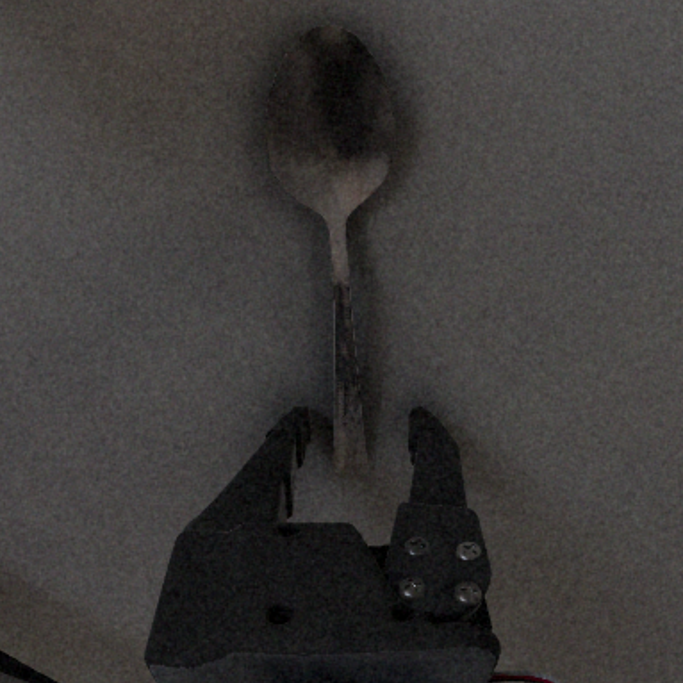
Query: What's nearer the camera in this picture, pixel (45, 430) or the silver spoon at pixel (329, 131)?
Result: The silver spoon at pixel (329, 131).
Query: how much further back is pixel (147, 535) compared to pixel (594, 307)
Result: ~4.5 centimeters.
Query: Find the distance between pixel (211, 230) and the camera.
Result: ~14.5 centimeters.
Query: Which object lies further away from the lens, pixel (32, 125) or pixel (601, 396)?
Result: Pixel (601, 396).
Query: How distant is the silver spoon at pixel (329, 131) from pixel (147, 535)?
Result: ~17.3 centimeters.
Query: depth from camera for pixel (494, 457)
Result: ~19.0 centimeters.
